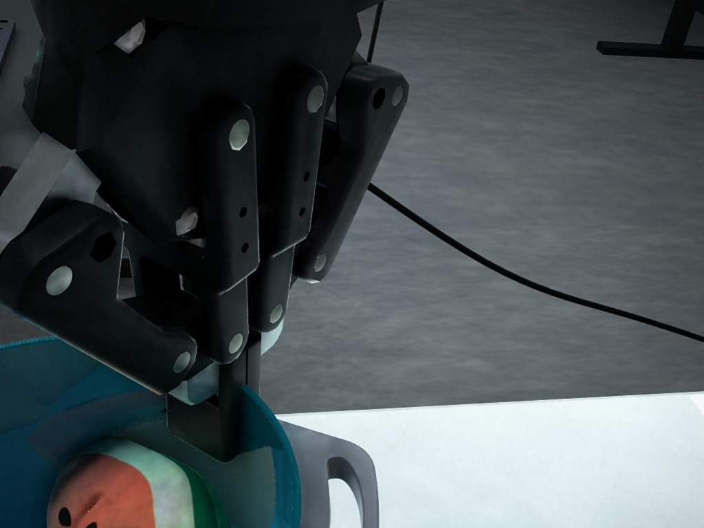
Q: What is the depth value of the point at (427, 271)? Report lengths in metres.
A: 2.115 metres
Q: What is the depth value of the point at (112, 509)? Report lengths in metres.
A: 0.229 metres
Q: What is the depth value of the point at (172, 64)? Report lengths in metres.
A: 0.157 metres
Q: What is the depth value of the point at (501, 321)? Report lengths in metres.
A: 1.985 metres
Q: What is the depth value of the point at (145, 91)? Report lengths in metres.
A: 0.154 metres
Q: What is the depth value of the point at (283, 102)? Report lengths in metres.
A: 0.187 metres
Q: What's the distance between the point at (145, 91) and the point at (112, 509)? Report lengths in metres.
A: 0.123 metres
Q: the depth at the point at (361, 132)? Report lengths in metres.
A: 0.223 metres
